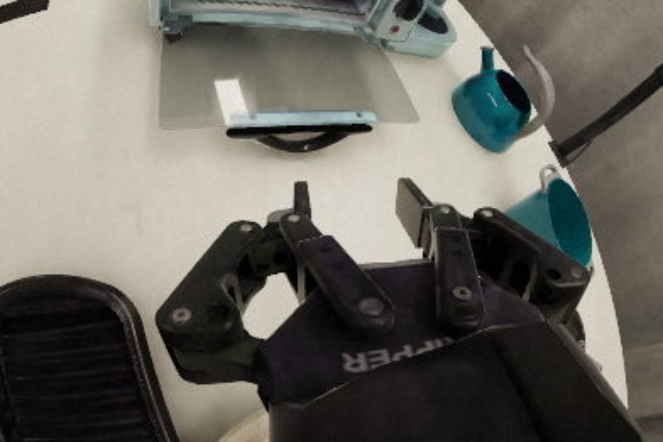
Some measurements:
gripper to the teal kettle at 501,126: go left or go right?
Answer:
Right.
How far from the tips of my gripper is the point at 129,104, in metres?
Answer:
About 0.232 metres.
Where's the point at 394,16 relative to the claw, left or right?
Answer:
Right.
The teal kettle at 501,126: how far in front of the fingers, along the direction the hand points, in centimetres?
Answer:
About 19.9 centimetres.
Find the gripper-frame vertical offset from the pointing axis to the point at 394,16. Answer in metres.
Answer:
Up: 0.124 metres.
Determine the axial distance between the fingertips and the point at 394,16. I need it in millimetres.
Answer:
About 237 millimetres.
